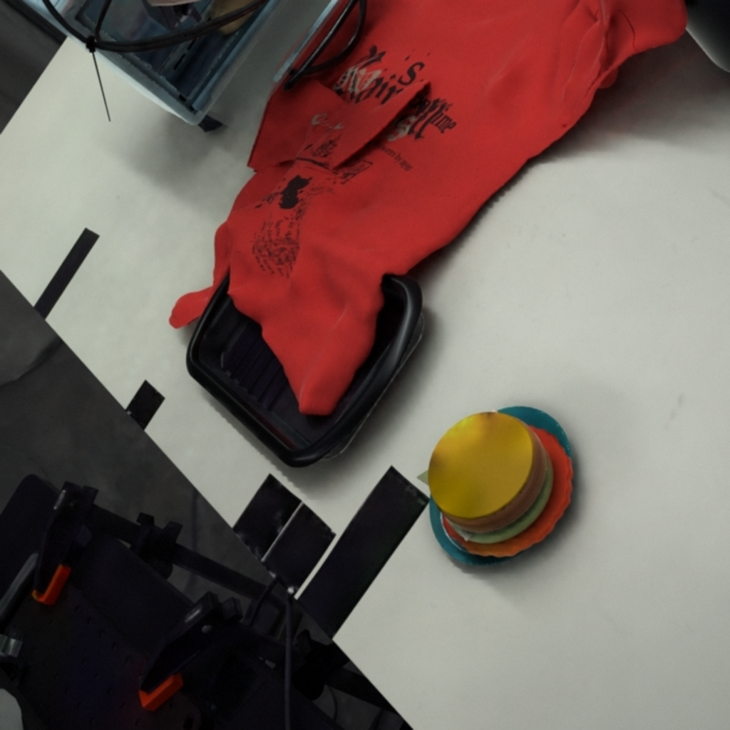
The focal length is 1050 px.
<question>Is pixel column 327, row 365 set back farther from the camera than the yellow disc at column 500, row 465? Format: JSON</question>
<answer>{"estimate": true}</answer>
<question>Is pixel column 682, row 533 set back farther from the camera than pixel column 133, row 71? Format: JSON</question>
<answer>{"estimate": false}</answer>
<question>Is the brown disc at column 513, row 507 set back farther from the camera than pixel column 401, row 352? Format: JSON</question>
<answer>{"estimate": false}</answer>
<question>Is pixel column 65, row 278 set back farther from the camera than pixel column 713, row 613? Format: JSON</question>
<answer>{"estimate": true}</answer>
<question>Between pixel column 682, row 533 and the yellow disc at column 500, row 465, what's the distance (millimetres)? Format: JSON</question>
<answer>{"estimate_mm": 99}</answer>
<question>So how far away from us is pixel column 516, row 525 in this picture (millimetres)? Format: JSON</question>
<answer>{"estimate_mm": 564}</answer>
